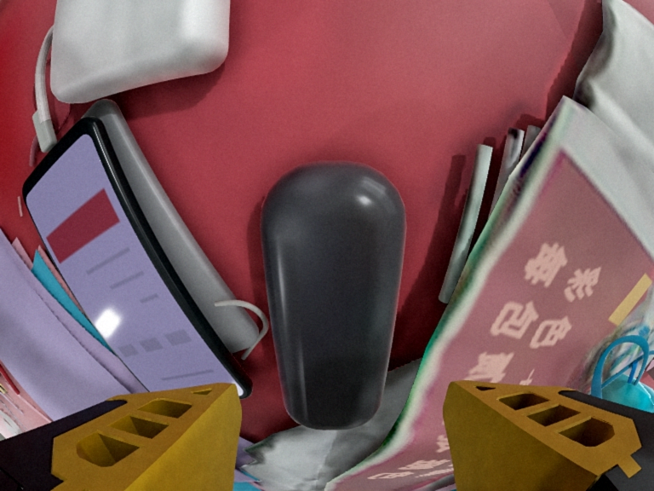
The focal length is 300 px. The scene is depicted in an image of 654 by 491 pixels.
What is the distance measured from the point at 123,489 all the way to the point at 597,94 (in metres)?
0.186

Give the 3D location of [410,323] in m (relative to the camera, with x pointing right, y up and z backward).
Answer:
(0.042, -0.039, -0.141)

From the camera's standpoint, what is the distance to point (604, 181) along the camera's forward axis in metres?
0.092

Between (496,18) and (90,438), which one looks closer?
(90,438)

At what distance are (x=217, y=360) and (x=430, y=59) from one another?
161 millimetres

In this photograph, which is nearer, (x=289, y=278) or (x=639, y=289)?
(x=289, y=278)

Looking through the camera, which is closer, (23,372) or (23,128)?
(23,128)

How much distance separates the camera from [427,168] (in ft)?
0.364

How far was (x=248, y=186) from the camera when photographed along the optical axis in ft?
0.374

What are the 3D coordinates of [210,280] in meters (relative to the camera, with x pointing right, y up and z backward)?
(-0.051, -0.015, -0.122)

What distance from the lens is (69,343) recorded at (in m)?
0.146

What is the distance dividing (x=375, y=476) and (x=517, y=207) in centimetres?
17.7

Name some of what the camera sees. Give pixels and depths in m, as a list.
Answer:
- pale thin strip [480, 180]: 0.097 m
- grey rounded bar [174, 233]: 0.113 m
- black phone [120, 257]: 0.108 m
- black glasses case [321, 273]: 0.092 m
- teal paper sheet [43, 273]: 0.125 m

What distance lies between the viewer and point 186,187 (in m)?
0.114

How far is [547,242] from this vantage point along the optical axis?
4.04 inches

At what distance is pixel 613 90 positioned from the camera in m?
0.077

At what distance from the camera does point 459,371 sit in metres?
0.118

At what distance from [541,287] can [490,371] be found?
0.152 feet
